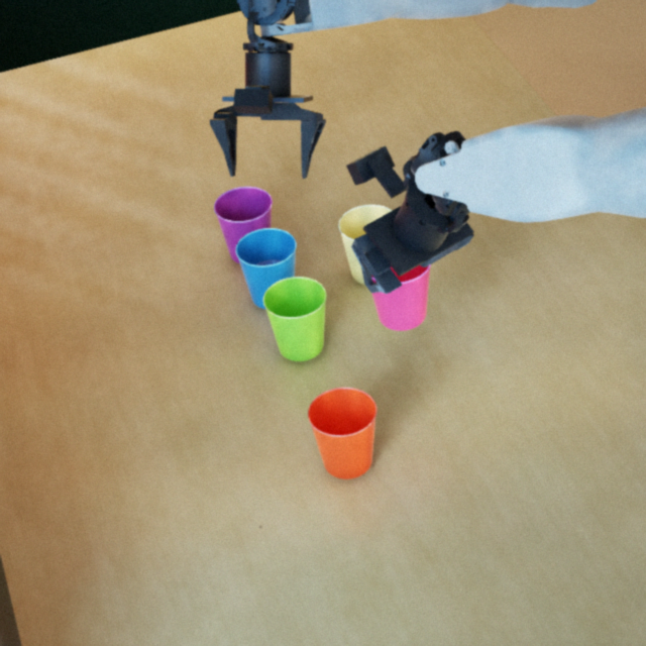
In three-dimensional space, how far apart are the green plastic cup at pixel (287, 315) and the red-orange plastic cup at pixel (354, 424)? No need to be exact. 0.2m
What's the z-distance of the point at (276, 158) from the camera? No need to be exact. 2.2m
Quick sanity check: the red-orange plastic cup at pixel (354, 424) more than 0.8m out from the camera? Yep
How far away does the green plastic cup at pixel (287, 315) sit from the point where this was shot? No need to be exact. 1.9m
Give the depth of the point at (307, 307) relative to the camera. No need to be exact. 1.9m
